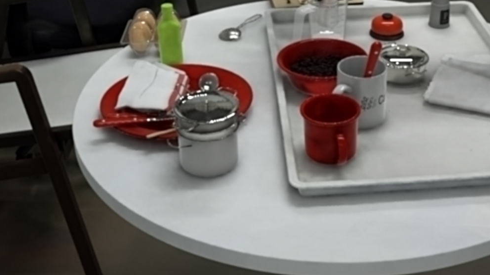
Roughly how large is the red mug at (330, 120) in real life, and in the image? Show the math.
Real size ~ 11.3 cm
Edge pixels: (330, 93), (330, 164)
Apparent size = 164 - 93 = 71 px
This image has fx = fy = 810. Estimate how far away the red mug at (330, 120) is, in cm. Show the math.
Distance from the camera = focal length * real size / apparent size = 810 * 11.3 / 71 = 128.9 cm
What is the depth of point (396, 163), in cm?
123.9
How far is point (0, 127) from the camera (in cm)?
200.9
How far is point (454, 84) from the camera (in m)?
1.408
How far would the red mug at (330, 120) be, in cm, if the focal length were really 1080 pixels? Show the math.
Distance from the camera = focal length * real size / apparent size = 1080 * 11.3 / 71 = 171.9 cm
